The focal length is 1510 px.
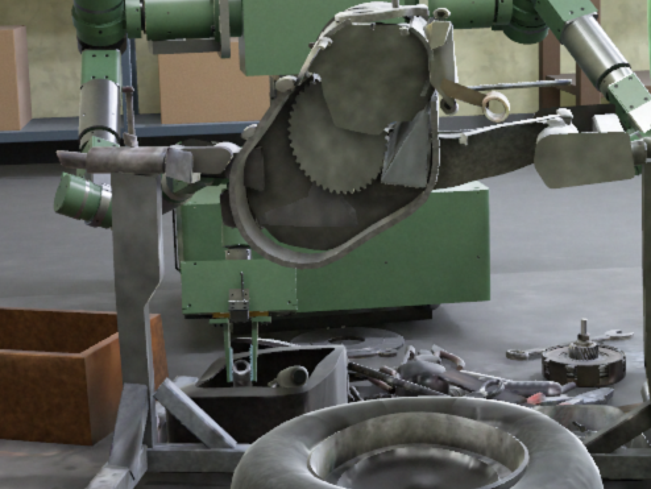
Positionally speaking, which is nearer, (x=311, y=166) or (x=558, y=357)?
(x=311, y=166)

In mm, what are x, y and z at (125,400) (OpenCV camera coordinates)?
(-241, 188, 1819)

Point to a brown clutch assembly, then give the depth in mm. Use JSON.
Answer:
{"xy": [616, 369], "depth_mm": 2230}

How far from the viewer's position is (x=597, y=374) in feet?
7.276

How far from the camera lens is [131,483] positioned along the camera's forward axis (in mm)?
1773

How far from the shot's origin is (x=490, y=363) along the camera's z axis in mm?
2375

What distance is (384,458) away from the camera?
5.502ft

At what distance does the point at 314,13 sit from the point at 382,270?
1.445 ft

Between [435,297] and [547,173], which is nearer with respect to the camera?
[547,173]

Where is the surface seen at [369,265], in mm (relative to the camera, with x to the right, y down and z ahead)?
(73, 35, 2485)

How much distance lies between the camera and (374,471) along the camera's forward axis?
1661mm

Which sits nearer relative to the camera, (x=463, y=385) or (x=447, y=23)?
(x=447, y=23)

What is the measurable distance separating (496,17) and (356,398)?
803mm

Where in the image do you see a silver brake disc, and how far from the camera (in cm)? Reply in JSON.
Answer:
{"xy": [378, 343], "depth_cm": 248.8}

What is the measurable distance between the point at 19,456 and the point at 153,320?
32.0cm

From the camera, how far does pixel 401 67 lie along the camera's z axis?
5.444 ft

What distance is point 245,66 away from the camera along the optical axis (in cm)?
249.5

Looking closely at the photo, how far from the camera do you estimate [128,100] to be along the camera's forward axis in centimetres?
177.3

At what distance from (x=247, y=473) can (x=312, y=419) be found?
0.157m
